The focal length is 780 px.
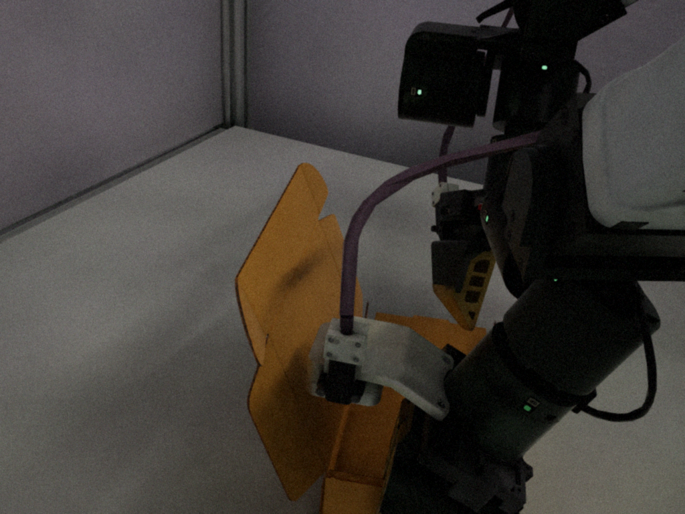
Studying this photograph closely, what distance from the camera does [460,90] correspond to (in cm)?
56.1

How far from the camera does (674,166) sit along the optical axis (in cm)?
25.1

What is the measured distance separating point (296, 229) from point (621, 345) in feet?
0.703

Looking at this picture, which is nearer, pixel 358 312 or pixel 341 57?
pixel 358 312

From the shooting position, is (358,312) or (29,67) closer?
(358,312)

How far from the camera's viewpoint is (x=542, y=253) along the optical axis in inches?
13.29

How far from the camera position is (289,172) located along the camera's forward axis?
96.6 cm

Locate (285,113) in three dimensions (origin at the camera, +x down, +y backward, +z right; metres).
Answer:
(-0.209, -1.139, -0.082)

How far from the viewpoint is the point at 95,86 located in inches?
35.38

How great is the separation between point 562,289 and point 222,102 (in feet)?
2.842

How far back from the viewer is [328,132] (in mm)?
1121

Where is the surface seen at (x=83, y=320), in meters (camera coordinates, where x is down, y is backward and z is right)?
(0.053, -0.659, -0.218)

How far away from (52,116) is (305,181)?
1.467 feet

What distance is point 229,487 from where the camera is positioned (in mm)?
505

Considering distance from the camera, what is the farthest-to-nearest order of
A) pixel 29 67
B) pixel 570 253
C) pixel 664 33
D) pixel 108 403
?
pixel 664 33
pixel 29 67
pixel 108 403
pixel 570 253

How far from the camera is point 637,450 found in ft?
1.844

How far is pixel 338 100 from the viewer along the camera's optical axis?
3.581 ft

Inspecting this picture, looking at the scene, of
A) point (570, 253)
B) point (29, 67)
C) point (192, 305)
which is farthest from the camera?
point (29, 67)

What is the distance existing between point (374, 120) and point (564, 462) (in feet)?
2.096

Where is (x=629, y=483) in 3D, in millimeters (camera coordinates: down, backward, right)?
(154, -532, 195)

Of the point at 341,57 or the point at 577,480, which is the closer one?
the point at 577,480

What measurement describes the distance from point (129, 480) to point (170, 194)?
44.3 centimetres

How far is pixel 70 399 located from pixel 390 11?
0.659m
